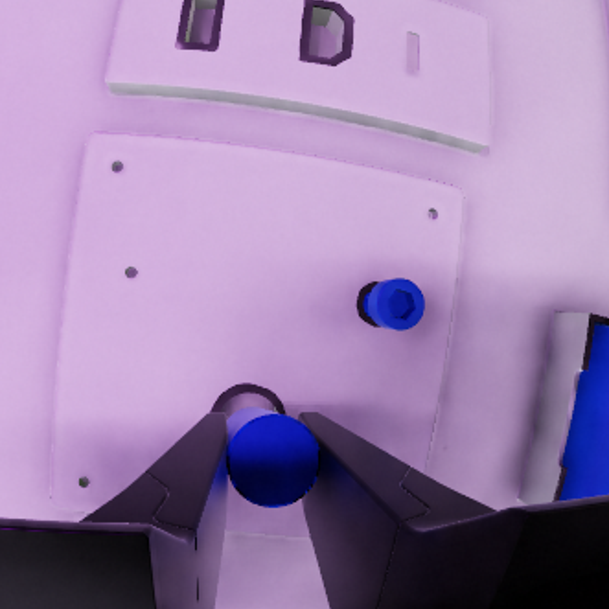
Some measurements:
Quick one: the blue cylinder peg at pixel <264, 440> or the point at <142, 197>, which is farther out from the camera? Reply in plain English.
Between the point at <142, 197> and the blue cylinder peg at pixel <264, 440>, the more distant from the lens is the point at <142, 197>.
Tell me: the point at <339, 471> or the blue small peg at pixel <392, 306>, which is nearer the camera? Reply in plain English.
Between the blue small peg at pixel <392, 306> and the point at <339, 471>, the nearer to the camera turns out to be the point at <339, 471>.
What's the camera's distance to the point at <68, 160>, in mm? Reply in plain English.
From where the picture was taken, the point at <68, 160> is about 141 mm away.
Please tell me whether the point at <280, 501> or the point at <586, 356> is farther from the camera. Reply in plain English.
For the point at <280, 501> versus the point at <586, 356>, the deeper object is the point at <586, 356>.
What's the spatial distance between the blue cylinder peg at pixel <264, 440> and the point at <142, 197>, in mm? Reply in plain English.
The distance from the blue cylinder peg at pixel <264, 440> to the point at <142, 197> is 82 mm.
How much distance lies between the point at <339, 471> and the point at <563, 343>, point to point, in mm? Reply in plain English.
As the crow flies, the point at <339, 471> to the point at <563, 343> is 114 mm.
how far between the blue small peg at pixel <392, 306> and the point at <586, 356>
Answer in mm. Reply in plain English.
The segment joining the blue small peg at pixel <392, 306> and the point at <586, 356> has a length of 68 mm.
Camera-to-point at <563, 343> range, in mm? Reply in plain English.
The point at <563, 343> lies at roughly 160 mm from the camera.
